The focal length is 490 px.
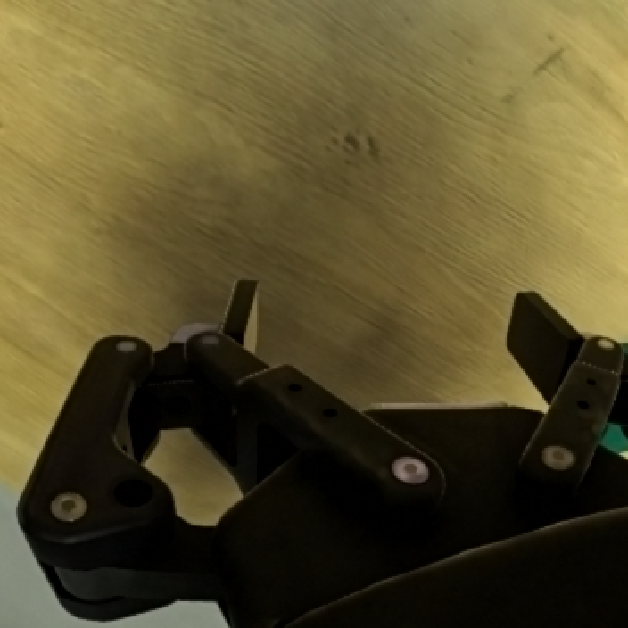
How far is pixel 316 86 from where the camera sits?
20.2 centimetres

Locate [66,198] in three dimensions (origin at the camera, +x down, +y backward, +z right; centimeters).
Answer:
(-5.4, -22.3, -12.6)

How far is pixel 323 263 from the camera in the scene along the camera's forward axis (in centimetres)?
24.3

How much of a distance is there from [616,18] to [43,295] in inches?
13.61

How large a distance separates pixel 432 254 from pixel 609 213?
0.352 feet

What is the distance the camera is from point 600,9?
185 mm

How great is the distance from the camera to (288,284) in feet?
0.814

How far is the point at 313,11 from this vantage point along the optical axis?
0.186m

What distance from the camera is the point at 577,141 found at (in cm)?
21.8

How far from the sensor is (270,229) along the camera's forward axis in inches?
9.21

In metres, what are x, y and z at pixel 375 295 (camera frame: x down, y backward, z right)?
(-0.009, -0.253, 0.032)

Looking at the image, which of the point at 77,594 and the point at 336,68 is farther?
the point at 336,68

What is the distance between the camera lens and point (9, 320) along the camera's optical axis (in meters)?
0.256

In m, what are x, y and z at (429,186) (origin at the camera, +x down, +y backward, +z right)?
(-0.060, -0.226, 0.056)

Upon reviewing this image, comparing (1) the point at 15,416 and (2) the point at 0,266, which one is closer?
(2) the point at 0,266

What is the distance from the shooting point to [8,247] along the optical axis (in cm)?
23.4

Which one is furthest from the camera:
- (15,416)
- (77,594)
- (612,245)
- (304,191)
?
(15,416)

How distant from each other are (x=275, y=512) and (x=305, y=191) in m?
0.178

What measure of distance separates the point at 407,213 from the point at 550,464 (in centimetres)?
17.7

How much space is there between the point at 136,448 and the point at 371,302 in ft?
0.550

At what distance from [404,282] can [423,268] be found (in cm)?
1.2

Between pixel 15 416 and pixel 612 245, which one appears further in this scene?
pixel 15 416

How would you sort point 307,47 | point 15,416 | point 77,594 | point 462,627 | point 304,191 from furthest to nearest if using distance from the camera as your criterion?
1. point 15,416
2. point 304,191
3. point 307,47
4. point 77,594
5. point 462,627
